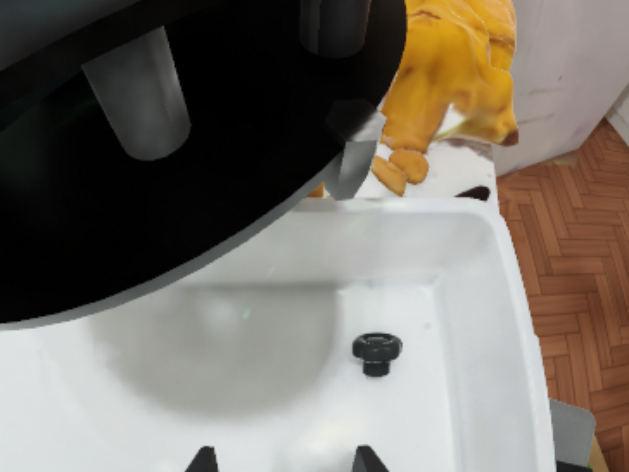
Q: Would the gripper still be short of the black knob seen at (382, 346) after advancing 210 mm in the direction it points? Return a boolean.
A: False
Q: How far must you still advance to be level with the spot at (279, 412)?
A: 129 mm
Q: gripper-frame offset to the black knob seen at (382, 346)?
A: Right: 66 mm, down: 76 mm, forward: 139 mm
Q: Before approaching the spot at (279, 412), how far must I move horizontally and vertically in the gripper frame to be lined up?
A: Left: 1 mm, down: 126 mm
